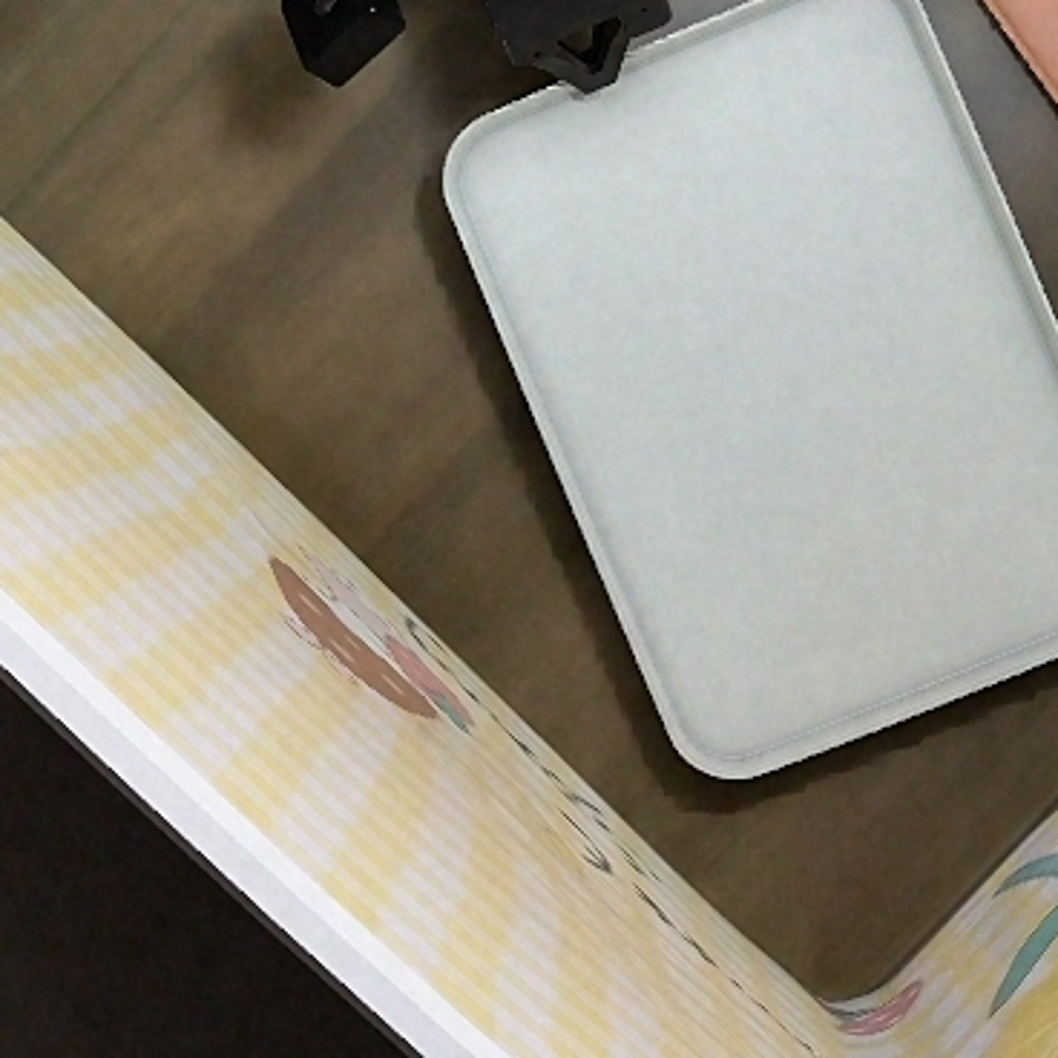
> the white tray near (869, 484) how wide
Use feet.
Close to 0.7 feet.
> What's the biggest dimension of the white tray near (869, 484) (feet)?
Looks like 1.0 feet.
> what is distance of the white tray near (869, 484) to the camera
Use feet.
Somewhere near 4.5 feet.
